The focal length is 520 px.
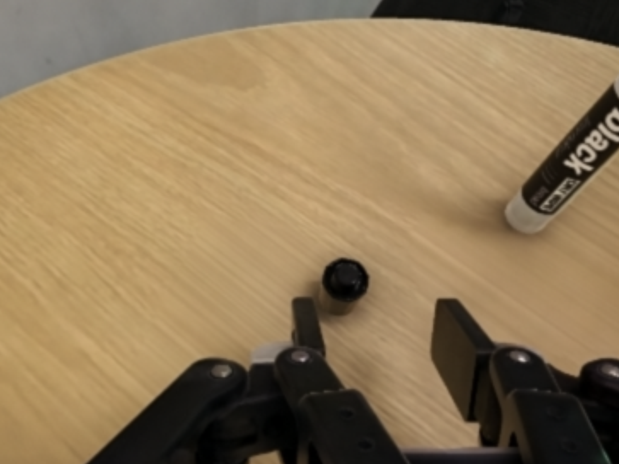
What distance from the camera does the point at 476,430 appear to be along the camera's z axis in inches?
7.95

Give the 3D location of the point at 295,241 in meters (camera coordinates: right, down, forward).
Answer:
(-0.008, 0.006, 0.234)

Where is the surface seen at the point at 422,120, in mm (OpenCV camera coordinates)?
(53, -53, 270)

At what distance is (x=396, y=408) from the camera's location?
20.3 centimetres

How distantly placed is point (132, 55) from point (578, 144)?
0.700ft

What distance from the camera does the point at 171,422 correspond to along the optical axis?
9.4 centimetres

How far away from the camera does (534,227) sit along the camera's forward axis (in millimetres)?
239

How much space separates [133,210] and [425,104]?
15.3 centimetres

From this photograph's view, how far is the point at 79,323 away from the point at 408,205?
0.15 m

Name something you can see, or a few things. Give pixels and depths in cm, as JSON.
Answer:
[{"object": "white black marker", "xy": [616, 132], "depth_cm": 18.1}]

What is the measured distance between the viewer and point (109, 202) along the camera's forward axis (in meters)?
0.24

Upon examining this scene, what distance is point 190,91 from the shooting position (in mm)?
268

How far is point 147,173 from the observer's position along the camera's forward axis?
0.24 meters

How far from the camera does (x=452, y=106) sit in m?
0.28
